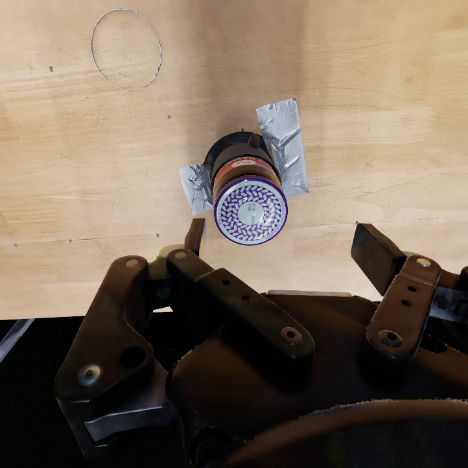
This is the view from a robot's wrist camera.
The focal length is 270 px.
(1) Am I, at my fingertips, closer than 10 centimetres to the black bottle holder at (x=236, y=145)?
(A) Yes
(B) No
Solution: B
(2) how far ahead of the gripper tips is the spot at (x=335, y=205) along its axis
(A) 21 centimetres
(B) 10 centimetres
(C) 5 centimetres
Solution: A
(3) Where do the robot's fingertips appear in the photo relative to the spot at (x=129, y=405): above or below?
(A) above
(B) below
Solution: A
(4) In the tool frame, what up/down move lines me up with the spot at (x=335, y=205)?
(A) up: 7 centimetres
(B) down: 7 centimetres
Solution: B
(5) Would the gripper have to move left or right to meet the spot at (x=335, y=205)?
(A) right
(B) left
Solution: A
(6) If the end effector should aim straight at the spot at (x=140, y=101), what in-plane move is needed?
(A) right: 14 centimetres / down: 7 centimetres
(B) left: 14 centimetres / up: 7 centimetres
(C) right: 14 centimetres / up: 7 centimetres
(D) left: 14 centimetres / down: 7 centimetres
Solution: B
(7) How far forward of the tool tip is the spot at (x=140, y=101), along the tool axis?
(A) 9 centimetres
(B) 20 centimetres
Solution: B
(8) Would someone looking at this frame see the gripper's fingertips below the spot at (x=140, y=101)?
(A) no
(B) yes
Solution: B
